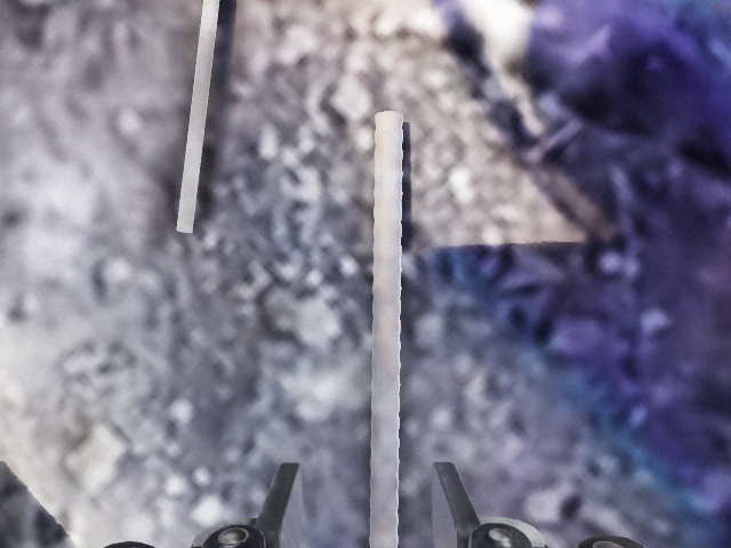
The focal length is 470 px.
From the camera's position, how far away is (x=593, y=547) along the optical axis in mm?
85

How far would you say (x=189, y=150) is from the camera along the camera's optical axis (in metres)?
0.145

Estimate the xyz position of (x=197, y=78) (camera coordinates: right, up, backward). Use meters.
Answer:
(-0.052, 0.061, -0.145)

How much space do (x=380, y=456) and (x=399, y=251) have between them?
2.45 inches

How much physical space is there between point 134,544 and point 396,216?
103 mm

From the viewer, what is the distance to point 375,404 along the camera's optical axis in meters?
0.143

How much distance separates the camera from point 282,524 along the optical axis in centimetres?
10.1

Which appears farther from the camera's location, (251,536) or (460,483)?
(460,483)

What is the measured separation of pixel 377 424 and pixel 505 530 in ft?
0.185

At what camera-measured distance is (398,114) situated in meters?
0.144

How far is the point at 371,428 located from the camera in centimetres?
14.5

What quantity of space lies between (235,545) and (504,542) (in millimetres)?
50

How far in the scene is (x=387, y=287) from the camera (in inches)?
5.60

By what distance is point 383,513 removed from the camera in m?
0.141

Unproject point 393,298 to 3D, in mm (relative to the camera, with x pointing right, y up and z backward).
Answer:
(9, -7, -142)

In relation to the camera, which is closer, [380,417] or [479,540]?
[479,540]
